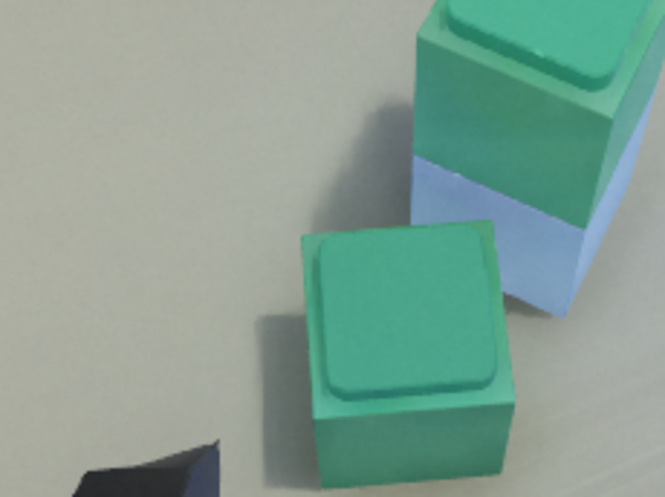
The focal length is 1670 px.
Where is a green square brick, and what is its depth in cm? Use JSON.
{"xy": [406, 299], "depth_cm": 26.2}
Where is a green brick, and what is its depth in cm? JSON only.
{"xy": [588, 67], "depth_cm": 23.8}
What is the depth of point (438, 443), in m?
0.27
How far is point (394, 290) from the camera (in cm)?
26.3
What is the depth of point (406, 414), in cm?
25.9
